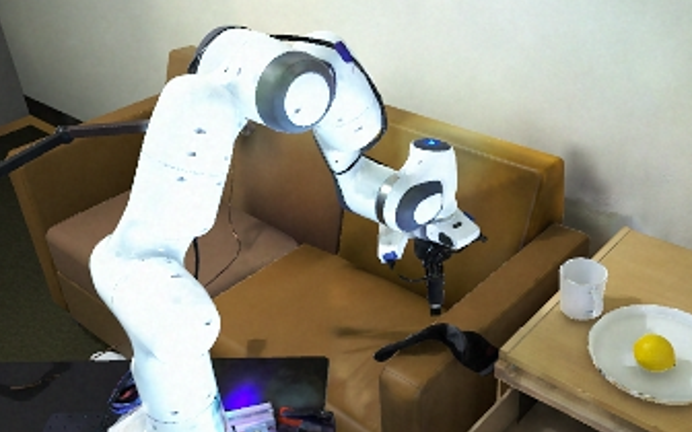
### Kindly provide the distance between point <641, 424> and the yellow lemon at pixel <647, 352>. Answer in cm.
13 cm

### i need the depth for the yellow lemon at pixel <647, 352>
Answer in cm.
135 cm

### depth of the white mug at pixel <581, 278>
Answer in cm.
155 cm

### Looking at this photo, would you say the dark grey sock at pixel <476, 350> is nearer to the camera than point <145, 416>? Return a boolean.
false

